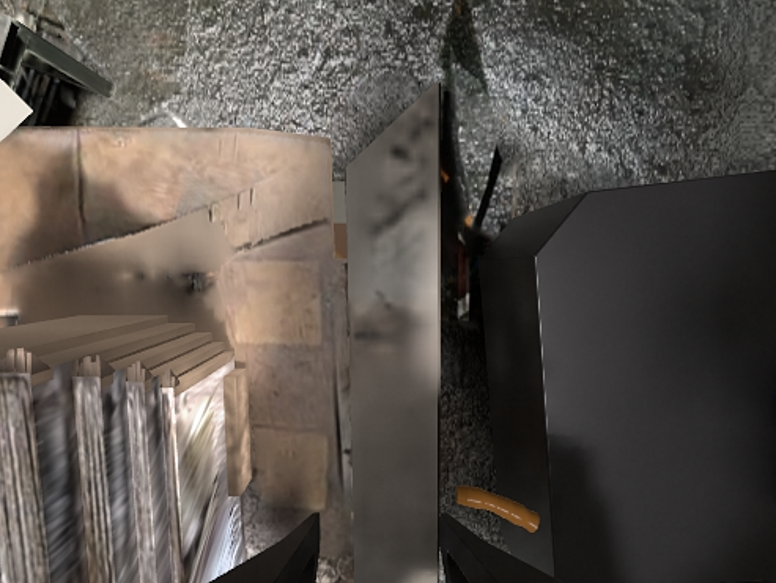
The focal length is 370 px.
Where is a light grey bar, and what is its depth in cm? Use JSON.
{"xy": [376, 183], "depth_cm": 13.5}
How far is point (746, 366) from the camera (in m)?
0.41
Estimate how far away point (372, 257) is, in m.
0.14
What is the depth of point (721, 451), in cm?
41.7
